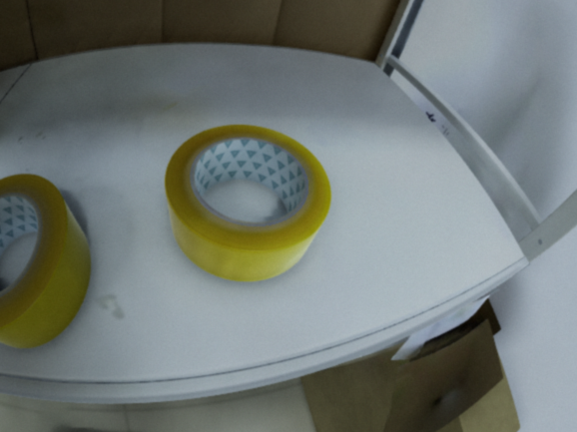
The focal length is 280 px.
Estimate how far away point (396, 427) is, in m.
0.26
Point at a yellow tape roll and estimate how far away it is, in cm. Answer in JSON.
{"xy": [213, 236], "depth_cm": 15.6}
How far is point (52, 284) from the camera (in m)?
0.12
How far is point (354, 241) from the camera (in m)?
0.23
